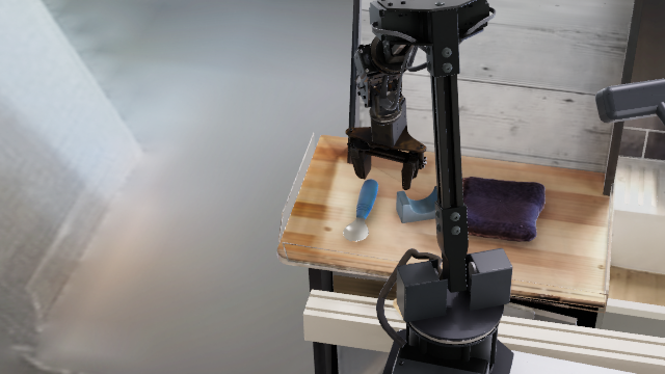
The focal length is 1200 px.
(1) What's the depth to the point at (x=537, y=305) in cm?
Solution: 146
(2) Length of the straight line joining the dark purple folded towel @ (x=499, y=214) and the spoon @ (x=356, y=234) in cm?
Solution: 18
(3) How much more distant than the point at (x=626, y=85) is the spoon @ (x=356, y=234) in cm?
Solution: 50
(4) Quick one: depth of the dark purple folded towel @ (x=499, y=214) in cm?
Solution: 148
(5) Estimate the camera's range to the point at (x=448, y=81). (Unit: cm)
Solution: 108
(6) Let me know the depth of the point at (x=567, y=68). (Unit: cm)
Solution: 150
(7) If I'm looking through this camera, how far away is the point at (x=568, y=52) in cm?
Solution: 149
